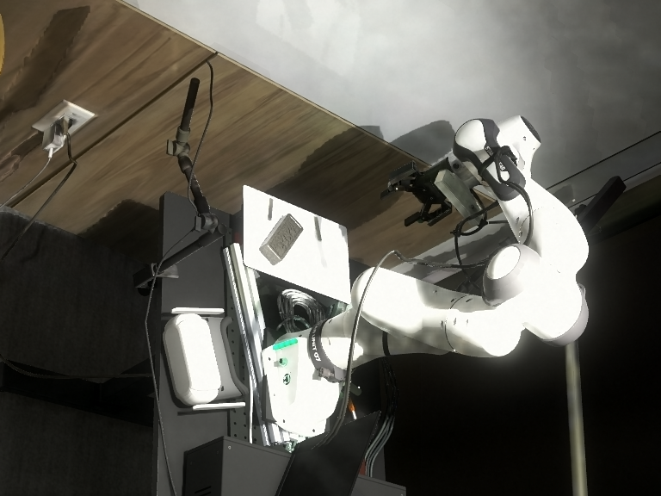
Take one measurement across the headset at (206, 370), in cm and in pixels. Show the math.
Actual size ≈ 20.8 cm
Edges: (193, 308), (214, 408)
Size in pixels = √((214 − 193)² + (408 − 308)²) = 102 px
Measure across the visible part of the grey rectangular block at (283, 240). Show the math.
Actual size ≈ 5.6 cm
Edges: (270, 231), (291, 246)
Size in pixels = √((291 − 270)² + (246 − 231)²) = 26 px
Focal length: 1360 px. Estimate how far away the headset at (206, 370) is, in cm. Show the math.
Depth = focal length × actual size / size in pixels = 1360 × 20.8 / 102 = 277.3 cm
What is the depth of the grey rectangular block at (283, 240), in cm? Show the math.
Depth = focal length × actual size / size in pixels = 1360 × 5.6 / 26 = 292.9 cm
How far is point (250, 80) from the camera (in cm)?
300.2
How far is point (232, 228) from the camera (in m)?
2.96
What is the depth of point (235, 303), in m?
2.85
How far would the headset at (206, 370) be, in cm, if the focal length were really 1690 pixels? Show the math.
Depth = focal length × actual size / size in pixels = 1690 × 20.8 / 102 = 344.6 cm
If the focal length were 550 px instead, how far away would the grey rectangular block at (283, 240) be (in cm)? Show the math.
Depth = focal length × actual size / size in pixels = 550 × 5.6 / 26 = 118.5 cm
